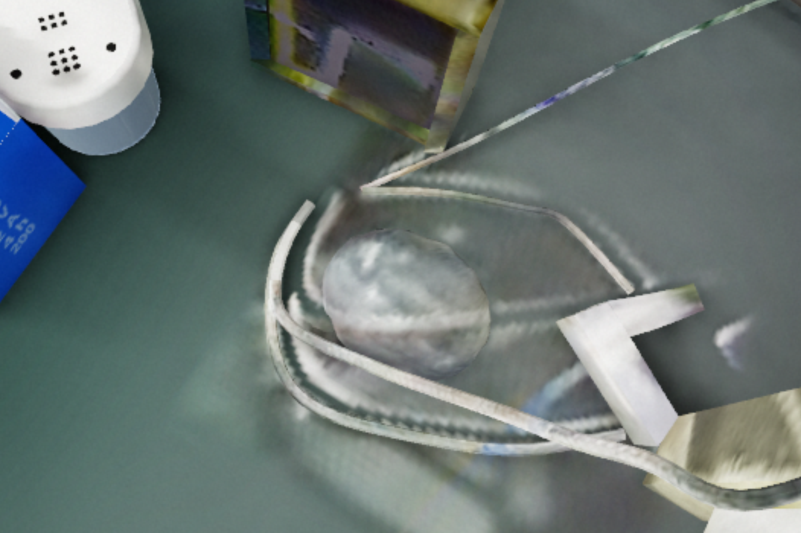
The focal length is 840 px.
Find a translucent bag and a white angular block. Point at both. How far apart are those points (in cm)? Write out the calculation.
Translucent bag: at (410, 284), depth ≈ 48.6 cm
White angular block: at (599, 340), depth ≈ 45.8 cm
Offset across the image ≈ 10.8 cm
Depth offset = 48.6 - 45.8 = 2.8 cm
Total distance = √(offset across the image² + depth offset²) = √(10.8² + 2.8²) = 11.2 cm
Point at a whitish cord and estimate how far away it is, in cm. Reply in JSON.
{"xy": [679, 475], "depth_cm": 28.7}
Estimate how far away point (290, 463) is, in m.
0.453
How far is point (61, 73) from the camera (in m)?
0.411
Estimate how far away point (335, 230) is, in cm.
49.6
